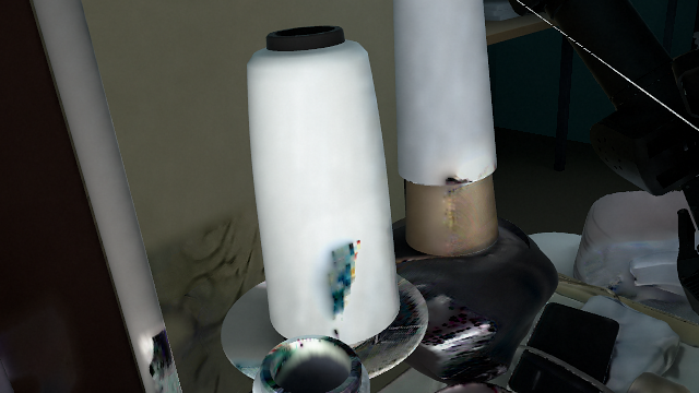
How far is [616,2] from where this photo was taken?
0.621 meters

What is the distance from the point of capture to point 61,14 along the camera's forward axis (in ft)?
0.625

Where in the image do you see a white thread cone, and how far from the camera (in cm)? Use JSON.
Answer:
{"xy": [309, 250], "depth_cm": 28.4}

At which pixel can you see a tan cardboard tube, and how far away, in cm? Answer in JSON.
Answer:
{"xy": [464, 217], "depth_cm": 39.2}

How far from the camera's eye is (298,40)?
0.260 meters

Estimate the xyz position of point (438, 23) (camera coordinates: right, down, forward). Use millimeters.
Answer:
(55, -107, 349)

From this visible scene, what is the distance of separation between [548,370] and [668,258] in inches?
10.08

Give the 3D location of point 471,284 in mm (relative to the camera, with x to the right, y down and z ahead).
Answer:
(79, 57, 367)

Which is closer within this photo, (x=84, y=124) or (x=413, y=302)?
(x=84, y=124)

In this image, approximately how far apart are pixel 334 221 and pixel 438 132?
126 mm

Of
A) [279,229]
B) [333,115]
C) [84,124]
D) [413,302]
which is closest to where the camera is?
[84,124]

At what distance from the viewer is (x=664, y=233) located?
2.140 ft

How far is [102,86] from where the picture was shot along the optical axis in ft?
0.680

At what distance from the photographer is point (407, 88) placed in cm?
37.4

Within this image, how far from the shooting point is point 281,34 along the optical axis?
0.933 ft

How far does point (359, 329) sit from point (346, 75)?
0.439 ft

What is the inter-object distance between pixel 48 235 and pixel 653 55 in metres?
0.631

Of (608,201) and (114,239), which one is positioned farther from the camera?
(608,201)

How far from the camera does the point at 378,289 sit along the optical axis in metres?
0.304
